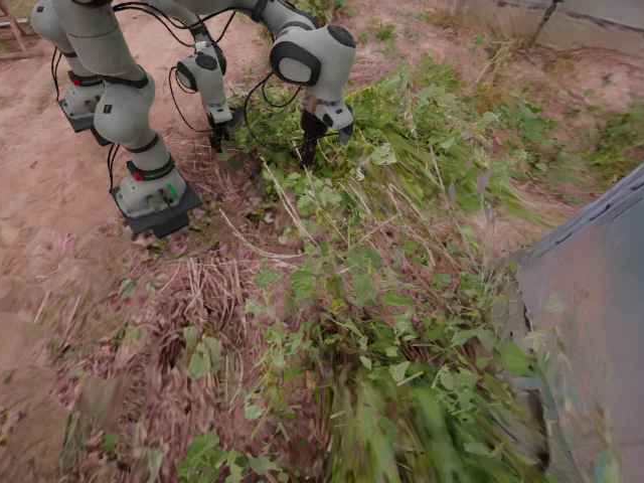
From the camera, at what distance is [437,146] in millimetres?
1315

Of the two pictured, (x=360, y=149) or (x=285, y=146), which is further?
(x=285, y=146)

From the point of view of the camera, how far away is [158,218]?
1.087m

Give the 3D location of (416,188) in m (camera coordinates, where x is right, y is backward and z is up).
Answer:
(0.378, -1.337, 0.217)

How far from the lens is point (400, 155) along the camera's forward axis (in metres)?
1.306

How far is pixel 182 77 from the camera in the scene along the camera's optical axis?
112.1 cm

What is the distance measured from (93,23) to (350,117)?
579mm

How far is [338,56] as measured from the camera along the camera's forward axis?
2.232 feet

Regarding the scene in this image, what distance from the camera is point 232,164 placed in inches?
55.95

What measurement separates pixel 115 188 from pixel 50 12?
0.569 m

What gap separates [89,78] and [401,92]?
3.903ft

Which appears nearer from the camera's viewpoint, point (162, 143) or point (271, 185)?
point (162, 143)

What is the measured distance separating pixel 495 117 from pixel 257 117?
1.118 metres

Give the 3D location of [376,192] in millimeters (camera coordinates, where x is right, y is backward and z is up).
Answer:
(203, -1225, 184)

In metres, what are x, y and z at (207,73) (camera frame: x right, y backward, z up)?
(-0.368, -1.062, 0.545)

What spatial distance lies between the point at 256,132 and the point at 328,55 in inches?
37.61

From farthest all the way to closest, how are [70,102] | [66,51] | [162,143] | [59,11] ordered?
[70,102] > [66,51] > [162,143] > [59,11]

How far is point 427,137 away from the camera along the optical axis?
1419 mm

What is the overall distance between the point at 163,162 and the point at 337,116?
58.6 cm

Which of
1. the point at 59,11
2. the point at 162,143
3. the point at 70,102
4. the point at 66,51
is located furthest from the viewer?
the point at 70,102

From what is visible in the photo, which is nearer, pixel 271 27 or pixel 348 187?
pixel 271 27

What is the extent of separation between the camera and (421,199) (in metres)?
1.344

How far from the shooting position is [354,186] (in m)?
1.234
